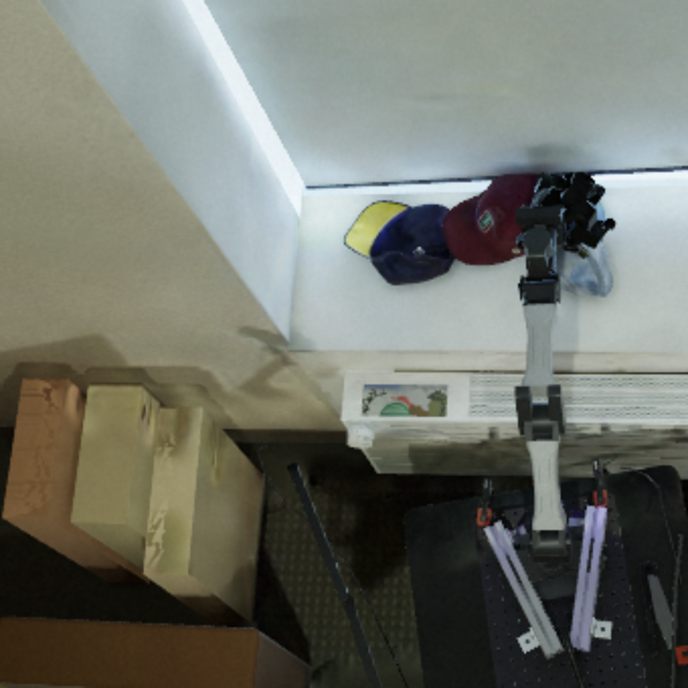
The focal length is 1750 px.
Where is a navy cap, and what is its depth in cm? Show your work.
Location: (405, 260)
Edges: (344, 242), (446, 242)
Apparent span = 446 − 344 = 102 px
True span ≈ 23.2 cm
Depth = focal length × true span / apparent span = 1750 × 23.2 / 102 = 398.0 cm
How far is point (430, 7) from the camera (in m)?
3.238
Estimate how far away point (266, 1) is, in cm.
322.6
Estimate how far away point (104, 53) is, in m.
2.773
